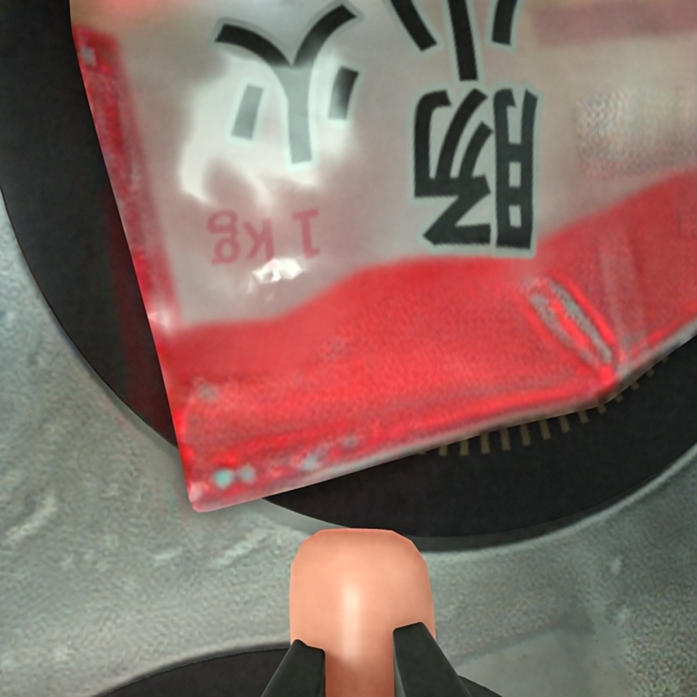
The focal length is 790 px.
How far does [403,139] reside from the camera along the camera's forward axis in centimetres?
20.4

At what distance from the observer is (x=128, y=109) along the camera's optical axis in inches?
8.18

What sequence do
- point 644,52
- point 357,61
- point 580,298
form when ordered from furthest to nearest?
point 580,298
point 644,52
point 357,61

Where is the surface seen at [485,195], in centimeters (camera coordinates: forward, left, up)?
(21.5, -3.7, 4.2)

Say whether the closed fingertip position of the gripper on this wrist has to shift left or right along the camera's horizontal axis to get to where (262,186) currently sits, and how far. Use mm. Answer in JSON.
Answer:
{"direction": "left", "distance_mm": 24}

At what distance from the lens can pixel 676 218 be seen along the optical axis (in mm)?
248

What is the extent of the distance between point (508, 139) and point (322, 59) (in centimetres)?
5.3

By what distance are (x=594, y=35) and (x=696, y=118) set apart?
4.4 centimetres

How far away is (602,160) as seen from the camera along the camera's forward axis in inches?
8.96

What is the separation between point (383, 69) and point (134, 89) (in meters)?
0.065

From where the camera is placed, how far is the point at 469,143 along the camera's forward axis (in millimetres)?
207

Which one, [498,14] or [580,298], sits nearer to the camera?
[498,14]

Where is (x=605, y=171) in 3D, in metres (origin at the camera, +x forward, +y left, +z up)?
(0.230, -0.075, 0.052)

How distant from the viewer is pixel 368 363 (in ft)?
0.740

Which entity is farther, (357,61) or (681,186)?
(681,186)

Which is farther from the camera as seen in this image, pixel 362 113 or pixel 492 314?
pixel 492 314

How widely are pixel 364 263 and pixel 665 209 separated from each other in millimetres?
101

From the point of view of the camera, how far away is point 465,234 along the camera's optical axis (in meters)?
0.218

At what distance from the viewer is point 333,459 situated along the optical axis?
9.19 inches

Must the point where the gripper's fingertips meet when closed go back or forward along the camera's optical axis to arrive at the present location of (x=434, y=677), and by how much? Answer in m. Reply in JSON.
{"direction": "back", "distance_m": 0.026}

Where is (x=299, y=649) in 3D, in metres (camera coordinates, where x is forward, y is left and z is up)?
(0.098, 0.006, -0.037)

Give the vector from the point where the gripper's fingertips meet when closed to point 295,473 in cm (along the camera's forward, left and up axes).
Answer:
(12.2, 1.7, 0.5)

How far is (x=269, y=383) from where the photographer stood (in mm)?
223

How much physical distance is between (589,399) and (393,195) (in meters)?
0.104

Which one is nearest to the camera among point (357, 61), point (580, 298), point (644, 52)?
point (357, 61)

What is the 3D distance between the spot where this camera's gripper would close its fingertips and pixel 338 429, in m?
0.123
